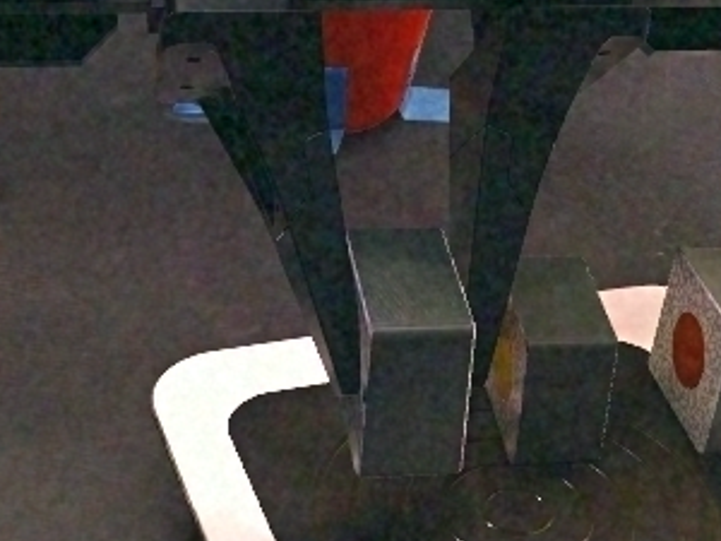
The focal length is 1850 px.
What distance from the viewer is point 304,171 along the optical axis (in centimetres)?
35.3

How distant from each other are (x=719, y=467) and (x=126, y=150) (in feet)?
0.830

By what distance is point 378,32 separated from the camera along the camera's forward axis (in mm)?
594

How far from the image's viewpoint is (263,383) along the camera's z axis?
451 millimetres

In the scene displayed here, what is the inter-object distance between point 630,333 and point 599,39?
0.464ft

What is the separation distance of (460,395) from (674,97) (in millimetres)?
327

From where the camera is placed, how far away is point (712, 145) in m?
0.632

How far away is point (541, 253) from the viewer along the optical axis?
1.868 ft

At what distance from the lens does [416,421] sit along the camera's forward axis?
0.360 metres

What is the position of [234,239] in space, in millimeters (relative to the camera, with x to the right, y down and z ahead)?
(-39, -10, 567)

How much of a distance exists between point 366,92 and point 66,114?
0.102m

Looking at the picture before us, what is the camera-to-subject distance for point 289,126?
0.352m

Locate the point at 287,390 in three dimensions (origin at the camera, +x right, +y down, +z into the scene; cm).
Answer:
(-1.8, 2.9, 44.9)

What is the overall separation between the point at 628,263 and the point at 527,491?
161mm

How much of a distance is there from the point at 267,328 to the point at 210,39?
19.9 centimetres

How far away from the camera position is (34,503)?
0.462 meters

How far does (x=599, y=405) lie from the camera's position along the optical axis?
1.376ft

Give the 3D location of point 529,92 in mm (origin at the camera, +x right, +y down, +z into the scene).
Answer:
(33, -34, 356)
